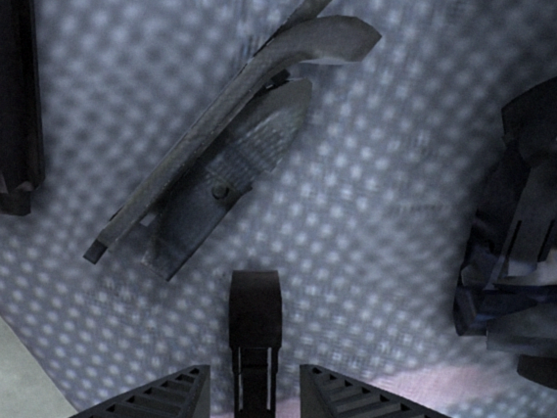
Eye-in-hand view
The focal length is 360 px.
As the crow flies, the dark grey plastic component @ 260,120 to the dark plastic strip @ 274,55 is 1.2 cm.
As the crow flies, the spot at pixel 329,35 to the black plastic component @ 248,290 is 5.9 cm.
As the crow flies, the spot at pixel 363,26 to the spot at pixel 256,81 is 2.2 cm.
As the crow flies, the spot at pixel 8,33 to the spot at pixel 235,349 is 8.6 cm.
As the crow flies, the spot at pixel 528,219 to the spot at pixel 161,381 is 8.8 cm.
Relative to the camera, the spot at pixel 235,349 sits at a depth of 9.0 cm.
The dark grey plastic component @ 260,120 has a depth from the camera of 7.2 cm.
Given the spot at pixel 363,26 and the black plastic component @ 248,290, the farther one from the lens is the black plastic component @ 248,290.
